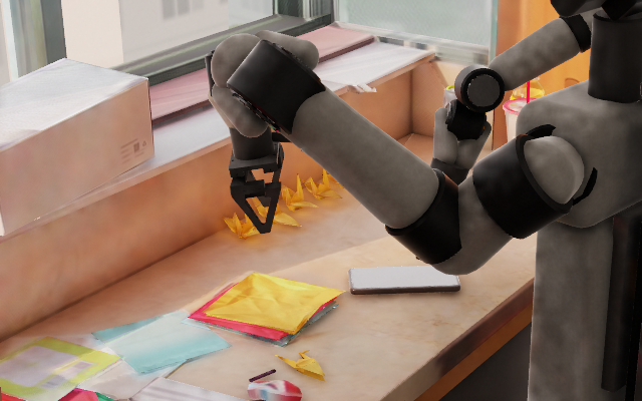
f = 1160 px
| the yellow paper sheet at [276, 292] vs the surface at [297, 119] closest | the surface at [297, 119] |
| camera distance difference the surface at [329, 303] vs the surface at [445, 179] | 0.51 m |
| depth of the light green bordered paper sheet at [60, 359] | 1.61 m |
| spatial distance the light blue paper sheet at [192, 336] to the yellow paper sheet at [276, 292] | 0.16 m |
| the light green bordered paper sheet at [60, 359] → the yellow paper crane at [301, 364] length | 0.33 m |
